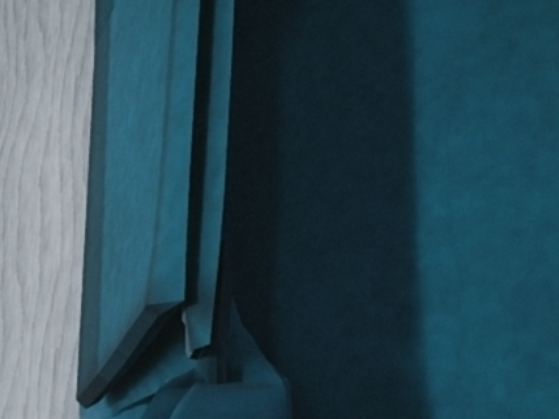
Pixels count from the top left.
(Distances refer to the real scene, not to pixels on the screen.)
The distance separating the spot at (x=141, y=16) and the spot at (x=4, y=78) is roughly 95 mm.
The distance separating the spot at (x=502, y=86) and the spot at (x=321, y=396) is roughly 56 mm.
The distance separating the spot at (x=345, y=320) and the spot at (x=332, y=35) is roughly 52 mm.
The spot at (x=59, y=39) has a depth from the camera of 242 mm.
